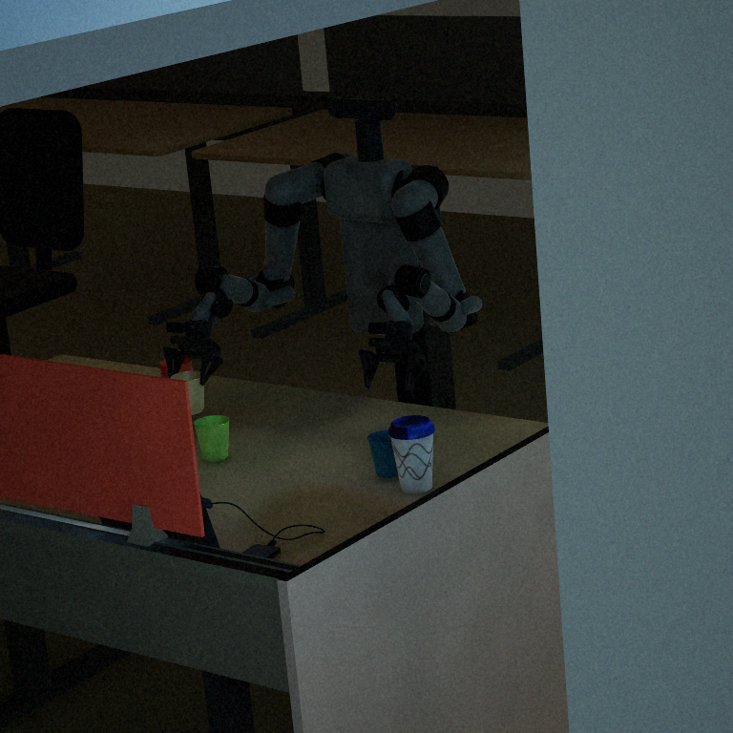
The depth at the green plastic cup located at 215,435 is 4.43 m.
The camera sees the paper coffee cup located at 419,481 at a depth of 4.15 m.
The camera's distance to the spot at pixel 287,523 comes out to 4.07 m.
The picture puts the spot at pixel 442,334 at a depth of 4.94 m.
